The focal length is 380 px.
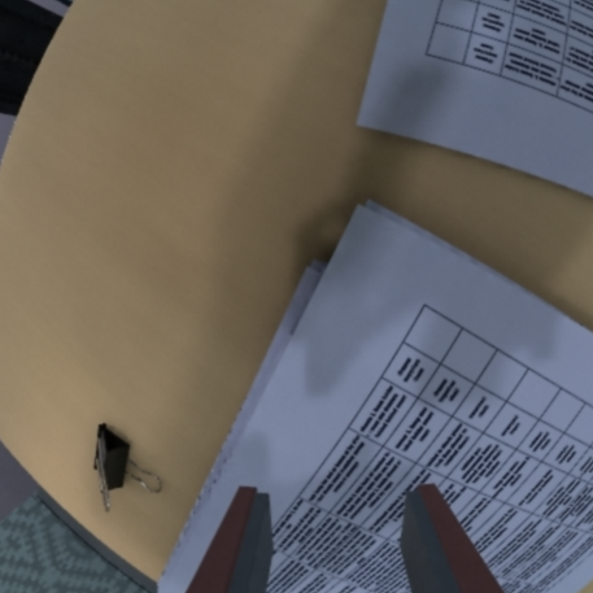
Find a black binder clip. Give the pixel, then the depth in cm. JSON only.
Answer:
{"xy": [116, 463], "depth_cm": 19.1}

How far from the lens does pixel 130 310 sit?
175 millimetres

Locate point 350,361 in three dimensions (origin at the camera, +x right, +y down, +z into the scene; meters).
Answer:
(0.019, 0.023, 0.132)

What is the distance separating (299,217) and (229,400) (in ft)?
0.293

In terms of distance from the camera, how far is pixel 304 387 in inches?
5.44

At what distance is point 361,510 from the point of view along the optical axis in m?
0.145

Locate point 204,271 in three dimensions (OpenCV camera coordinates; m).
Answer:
(-0.040, -0.010, 0.160)

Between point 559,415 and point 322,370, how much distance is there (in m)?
0.094

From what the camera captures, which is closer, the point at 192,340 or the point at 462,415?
the point at 462,415

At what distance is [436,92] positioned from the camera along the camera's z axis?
119 mm

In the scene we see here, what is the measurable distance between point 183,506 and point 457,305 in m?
0.190

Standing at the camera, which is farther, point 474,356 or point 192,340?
point 192,340

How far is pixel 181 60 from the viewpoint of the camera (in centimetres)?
14.3

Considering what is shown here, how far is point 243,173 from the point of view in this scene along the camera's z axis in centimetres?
14.7

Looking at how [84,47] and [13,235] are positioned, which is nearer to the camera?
[84,47]

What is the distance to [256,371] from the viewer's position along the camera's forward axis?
0.164 metres

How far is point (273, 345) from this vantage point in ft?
0.481

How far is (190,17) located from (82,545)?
3.620 ft
